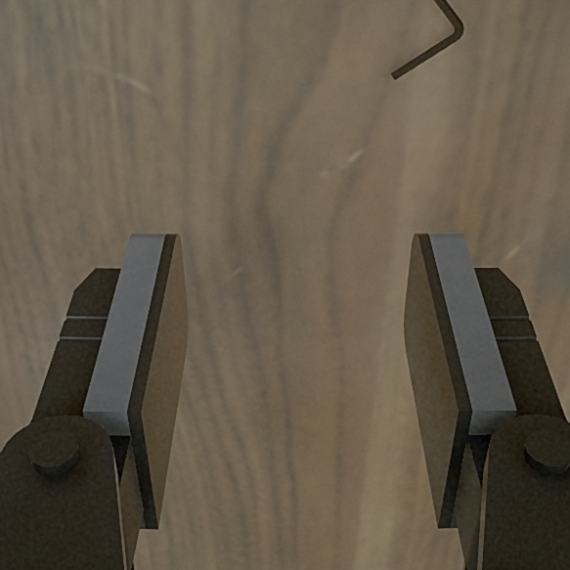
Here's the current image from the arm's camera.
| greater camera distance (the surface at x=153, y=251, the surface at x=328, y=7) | the surface at x=328, y=7 |
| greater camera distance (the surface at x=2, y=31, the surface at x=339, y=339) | the surface at x=339, y=339 |
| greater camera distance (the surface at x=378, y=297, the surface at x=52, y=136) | the surface at x=378, y=297 |
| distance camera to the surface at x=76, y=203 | 22.3 centimetres |
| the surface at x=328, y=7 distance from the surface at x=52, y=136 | 7.3 centimetres |
